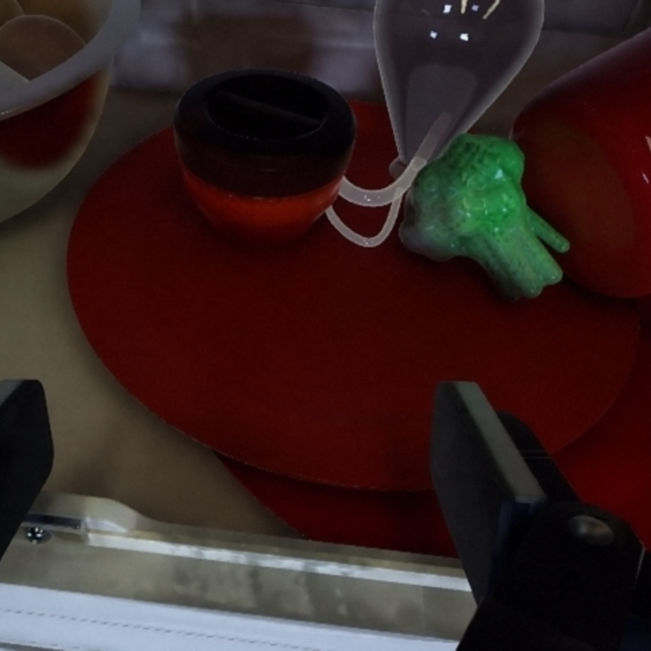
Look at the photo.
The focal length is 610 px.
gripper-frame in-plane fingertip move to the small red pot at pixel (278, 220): right by 0.9 centimetres and up by 1.5 centimetres
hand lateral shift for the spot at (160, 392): left by 2.7 centimetres
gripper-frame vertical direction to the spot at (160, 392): down
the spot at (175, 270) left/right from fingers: left by 3.0 centimetres
